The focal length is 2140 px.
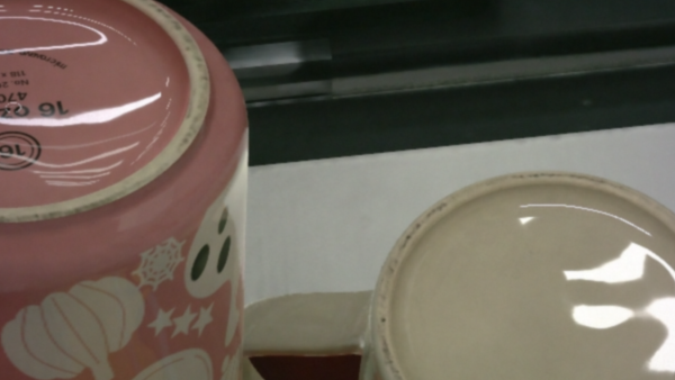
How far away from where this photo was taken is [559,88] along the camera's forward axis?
0.675 meters

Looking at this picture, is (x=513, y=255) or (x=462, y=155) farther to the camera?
(x=462, y=155)

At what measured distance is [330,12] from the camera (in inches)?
25.78

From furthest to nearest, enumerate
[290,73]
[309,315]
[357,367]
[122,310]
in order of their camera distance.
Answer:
[290,73], [357,367], [309,315], [122,310]

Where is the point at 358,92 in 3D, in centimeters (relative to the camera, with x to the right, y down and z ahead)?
(0.7, -3.1, 67.3)

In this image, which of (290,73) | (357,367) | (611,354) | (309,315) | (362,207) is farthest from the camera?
(290,73)

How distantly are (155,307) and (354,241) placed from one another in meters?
0.236

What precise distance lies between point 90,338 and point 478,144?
0.273 metres

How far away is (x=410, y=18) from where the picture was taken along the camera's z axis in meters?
0.662

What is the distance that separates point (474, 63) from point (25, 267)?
1.061ft

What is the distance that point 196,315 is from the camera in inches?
15.52

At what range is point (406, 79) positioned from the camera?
2.202 ft

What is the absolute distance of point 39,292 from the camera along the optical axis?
36.6cm

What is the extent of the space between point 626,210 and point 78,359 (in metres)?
0.131

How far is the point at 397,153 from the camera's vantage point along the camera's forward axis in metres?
0.632

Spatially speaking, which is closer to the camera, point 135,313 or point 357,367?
point 135,313

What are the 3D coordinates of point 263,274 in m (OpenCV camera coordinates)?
(-0.021, 0.024, 0.609)

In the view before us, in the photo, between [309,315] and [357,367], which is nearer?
[309,315]

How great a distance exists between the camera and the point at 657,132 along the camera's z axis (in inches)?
25.03

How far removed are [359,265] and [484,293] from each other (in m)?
0.171

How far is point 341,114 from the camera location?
66.9 centimetres

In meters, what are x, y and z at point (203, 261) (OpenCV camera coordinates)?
(-0.024, 0.013, 0.387)

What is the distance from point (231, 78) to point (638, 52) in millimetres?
296
